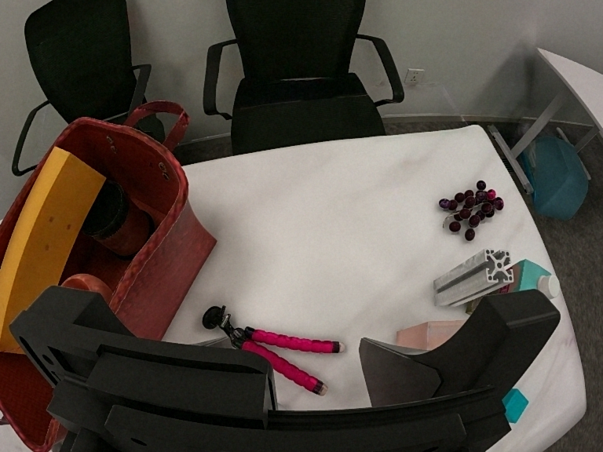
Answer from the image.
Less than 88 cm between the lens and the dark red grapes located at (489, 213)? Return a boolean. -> True
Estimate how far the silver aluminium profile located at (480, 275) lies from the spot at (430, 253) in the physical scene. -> 14.0 cm
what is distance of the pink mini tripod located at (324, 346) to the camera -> 33.2 cm
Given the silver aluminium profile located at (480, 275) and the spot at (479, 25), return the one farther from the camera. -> The spot at (479, 25)
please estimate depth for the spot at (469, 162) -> 47.8 cm
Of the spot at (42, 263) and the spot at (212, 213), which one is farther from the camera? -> The spot at (212, 213)
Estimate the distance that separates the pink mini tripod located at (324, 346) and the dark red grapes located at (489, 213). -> 34.3 cm
